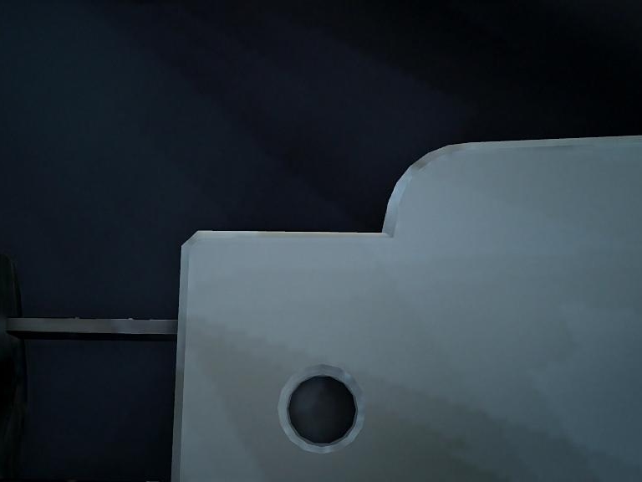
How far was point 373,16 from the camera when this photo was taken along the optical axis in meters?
0.14

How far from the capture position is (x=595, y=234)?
0.08 meters

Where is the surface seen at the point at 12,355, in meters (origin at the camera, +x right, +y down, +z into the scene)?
(-0.025, 0.009, 0.081)

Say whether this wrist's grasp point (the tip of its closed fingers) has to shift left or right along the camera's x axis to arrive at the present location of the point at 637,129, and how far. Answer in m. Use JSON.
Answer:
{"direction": "right", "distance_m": 0.031}

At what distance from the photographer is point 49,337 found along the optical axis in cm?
8.2

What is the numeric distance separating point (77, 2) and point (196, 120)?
0.03 meters

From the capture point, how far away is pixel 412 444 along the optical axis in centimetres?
7.2

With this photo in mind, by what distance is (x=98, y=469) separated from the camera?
5.08 inches

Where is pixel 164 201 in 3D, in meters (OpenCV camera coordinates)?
(-0.021, -0.005, 0.136)

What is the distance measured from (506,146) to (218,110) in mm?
68

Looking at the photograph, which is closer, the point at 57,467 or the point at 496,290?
the point at 496,290

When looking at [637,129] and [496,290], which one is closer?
[496,290]

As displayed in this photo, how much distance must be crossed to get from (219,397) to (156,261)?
0.06 m

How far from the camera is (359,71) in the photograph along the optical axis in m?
0.14

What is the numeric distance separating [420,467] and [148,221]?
72 mm

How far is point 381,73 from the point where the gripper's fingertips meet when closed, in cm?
5.6

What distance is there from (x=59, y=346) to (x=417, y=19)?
0.07 metres

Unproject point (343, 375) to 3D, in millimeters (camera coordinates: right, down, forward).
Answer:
(2, 10, 74)

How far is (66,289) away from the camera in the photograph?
0.13m

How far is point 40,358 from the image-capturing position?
132 millimetres

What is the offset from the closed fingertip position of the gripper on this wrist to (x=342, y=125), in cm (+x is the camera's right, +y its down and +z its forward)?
(-0.8, -2.5, 4.4)

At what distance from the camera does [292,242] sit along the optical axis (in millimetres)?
76

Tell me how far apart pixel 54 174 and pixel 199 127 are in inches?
0.82

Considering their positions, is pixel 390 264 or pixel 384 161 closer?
pixel 390 264

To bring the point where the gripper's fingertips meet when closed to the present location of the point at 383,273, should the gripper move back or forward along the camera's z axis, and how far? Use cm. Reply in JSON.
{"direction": "back", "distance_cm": 1.7}
